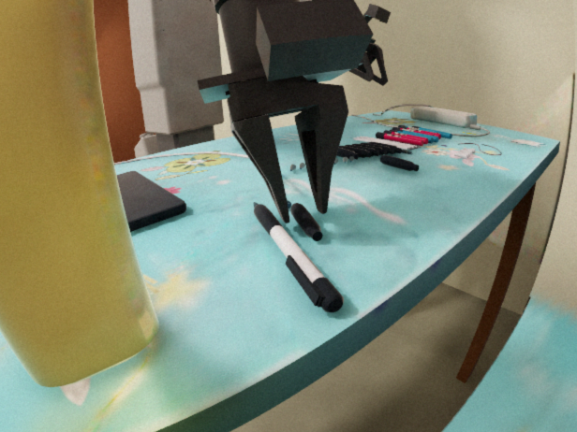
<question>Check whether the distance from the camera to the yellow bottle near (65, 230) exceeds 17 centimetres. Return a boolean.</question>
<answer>False</answer>
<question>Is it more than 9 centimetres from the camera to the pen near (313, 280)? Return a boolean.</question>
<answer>True</answer>
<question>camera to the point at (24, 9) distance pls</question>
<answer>5.9 centimetres.</answer>
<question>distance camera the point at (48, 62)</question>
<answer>7.0 centimetres.</answer>
